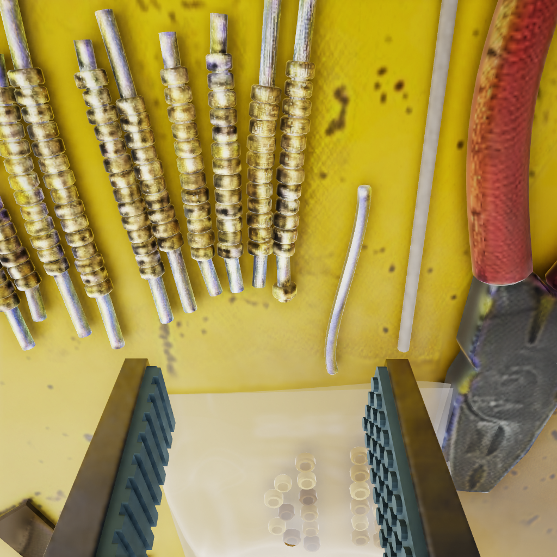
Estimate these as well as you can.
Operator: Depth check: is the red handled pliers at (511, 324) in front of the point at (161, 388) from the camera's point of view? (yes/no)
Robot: No.
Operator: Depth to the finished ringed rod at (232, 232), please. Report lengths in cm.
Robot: Around 11.7 centimeters.
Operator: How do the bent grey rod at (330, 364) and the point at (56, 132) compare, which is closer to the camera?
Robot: I'd say the point at (56, 132).
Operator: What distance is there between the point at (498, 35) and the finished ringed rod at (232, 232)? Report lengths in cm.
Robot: Estimated: 7.2 centimeters.
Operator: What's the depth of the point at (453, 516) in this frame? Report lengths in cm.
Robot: Around 7.4 centimeters.
